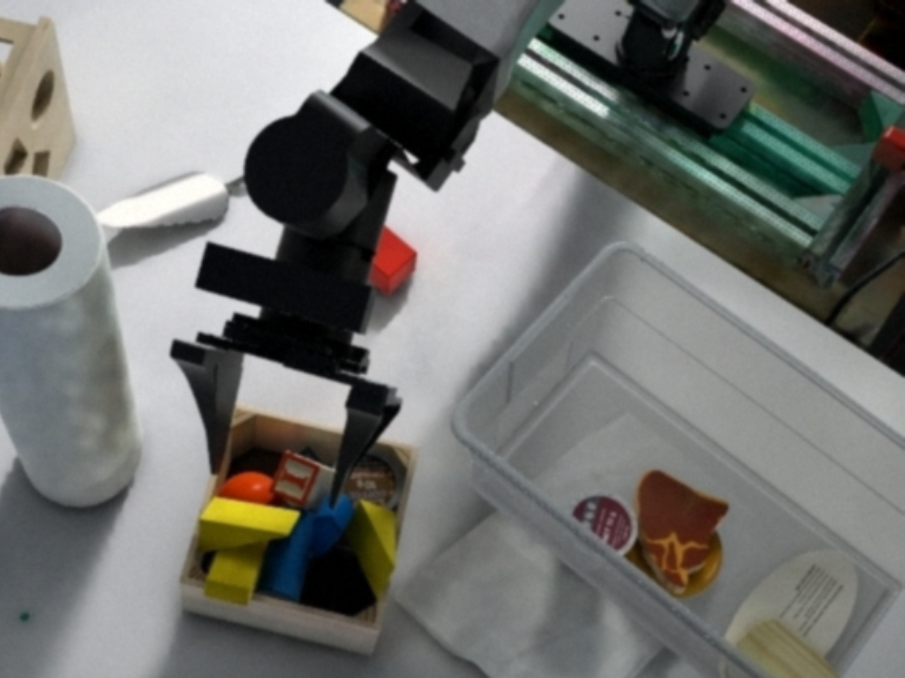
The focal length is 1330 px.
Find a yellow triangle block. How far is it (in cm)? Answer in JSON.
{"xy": [375, 532], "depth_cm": 86.1}
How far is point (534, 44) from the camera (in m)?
1.26
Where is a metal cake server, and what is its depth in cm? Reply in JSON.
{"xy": [171, 198], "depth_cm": 103.0}
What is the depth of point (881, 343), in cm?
230.3
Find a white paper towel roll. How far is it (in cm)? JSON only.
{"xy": [31, 323], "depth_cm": 68.7}
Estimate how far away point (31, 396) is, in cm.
76.3
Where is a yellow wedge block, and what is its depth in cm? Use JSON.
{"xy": [274, 523], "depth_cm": 85.4}
